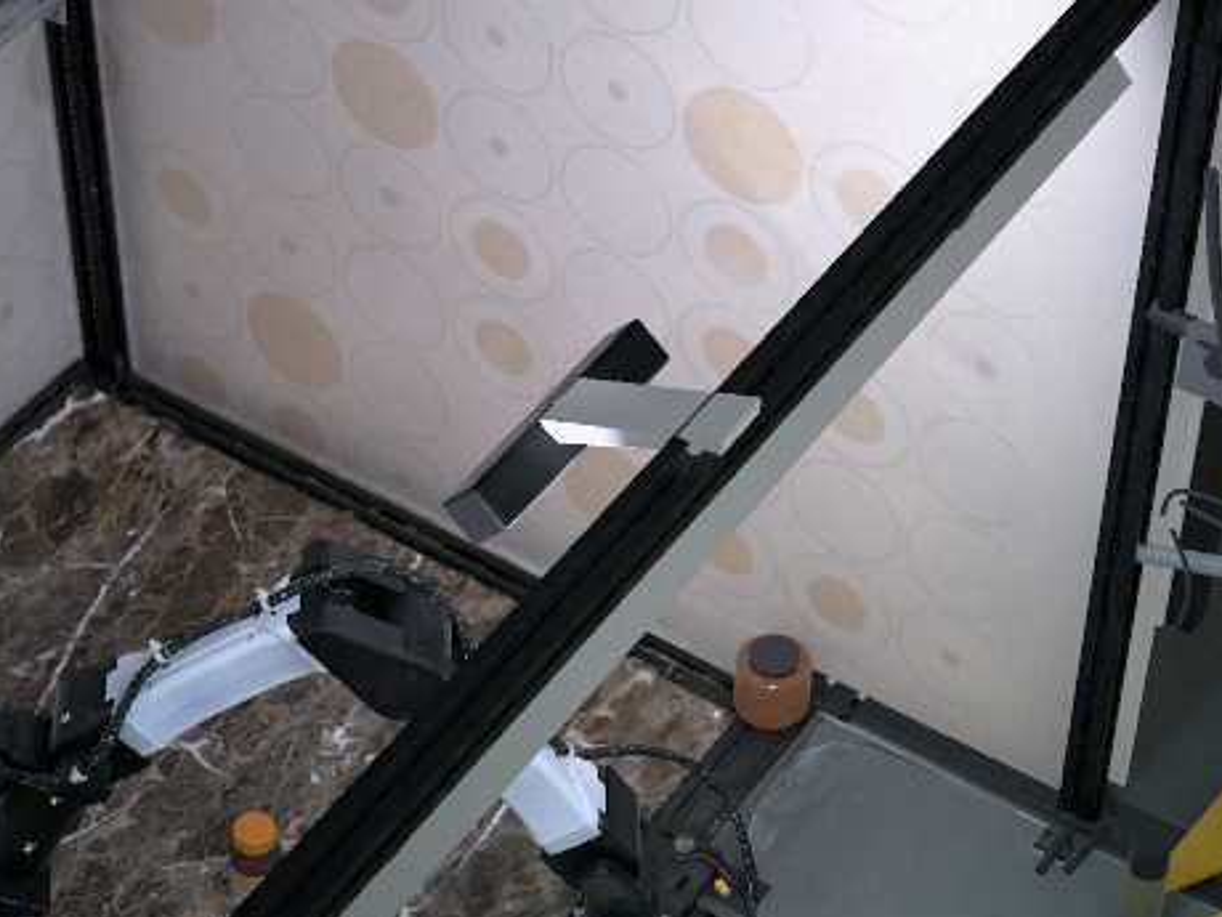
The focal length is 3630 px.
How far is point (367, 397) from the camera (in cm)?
320.5
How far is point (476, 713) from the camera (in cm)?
179.2
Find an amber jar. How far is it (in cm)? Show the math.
Position in the image: (785, 708)
Endpoints: (735, 681), (809, 681)
Size in pixels = 809 - 735 = 74 px
Physical size: about 6.1 cm
Distance = focal length * physical size / size in pixels = 3630 * 6.1 / 74 = 299.2 cm
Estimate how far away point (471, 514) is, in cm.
196.4
